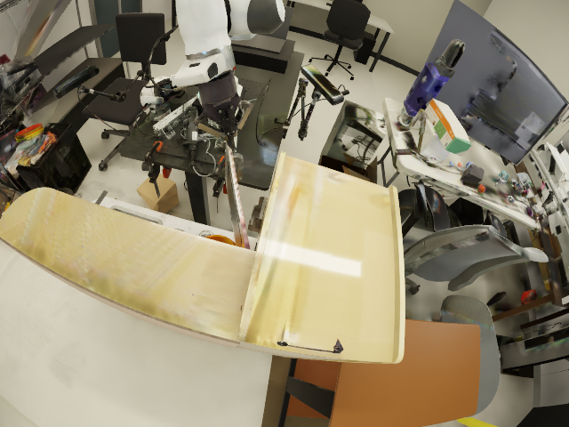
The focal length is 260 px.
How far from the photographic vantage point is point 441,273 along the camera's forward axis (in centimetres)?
105.9

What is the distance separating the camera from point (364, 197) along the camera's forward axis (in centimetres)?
53.9

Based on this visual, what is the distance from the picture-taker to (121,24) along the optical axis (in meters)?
1.09

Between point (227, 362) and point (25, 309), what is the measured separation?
136.2 cm

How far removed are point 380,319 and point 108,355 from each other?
1.38 meters

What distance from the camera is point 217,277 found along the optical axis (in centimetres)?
40.8

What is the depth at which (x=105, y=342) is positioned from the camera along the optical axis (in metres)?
1.02

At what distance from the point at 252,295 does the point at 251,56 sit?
4.239ft

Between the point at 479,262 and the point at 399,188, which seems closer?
the point at 479,262

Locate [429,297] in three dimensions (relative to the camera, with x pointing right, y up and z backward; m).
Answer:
(1.045, -0.604, -1.563)

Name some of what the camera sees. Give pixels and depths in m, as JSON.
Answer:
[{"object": "chair", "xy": [426, 249], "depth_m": 0.881}, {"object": "white carton", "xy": [430, 141], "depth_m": 1.053}, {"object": "microwave door", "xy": [244, 241], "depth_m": 0.464}]

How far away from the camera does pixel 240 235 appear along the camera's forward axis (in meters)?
0.50

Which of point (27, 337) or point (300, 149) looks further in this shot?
point (300, 149)

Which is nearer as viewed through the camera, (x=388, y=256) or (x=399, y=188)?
(x=388, y=256)

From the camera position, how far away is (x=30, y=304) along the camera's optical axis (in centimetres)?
95.2

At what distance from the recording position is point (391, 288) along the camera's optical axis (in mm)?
439

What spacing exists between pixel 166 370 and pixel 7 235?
104.9 cm

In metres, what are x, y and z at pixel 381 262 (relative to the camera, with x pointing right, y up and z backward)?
(0.188, -0.096, -0.464)
